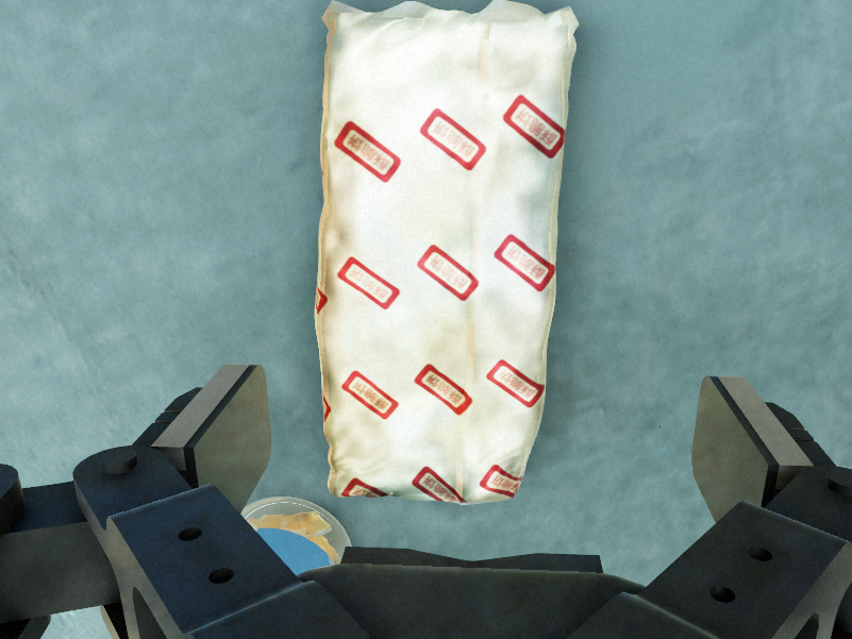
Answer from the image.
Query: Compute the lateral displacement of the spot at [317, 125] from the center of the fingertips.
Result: 55 mm left.
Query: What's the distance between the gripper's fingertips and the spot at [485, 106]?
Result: About 95 mm.
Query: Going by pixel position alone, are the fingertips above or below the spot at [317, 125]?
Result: Below.
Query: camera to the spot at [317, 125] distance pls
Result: About 245 mm.
